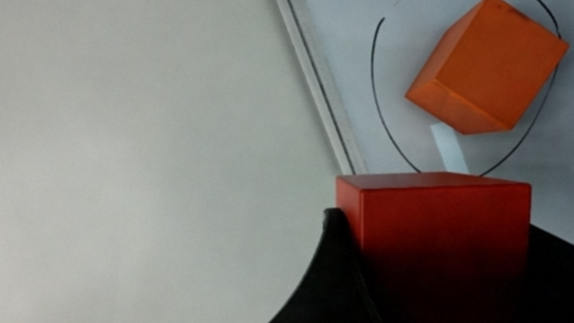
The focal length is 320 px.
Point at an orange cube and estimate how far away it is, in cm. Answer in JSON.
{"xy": [508, 73], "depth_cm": 16.1}
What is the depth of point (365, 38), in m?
0.208
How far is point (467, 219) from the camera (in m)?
0.090
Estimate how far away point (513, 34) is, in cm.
15.9
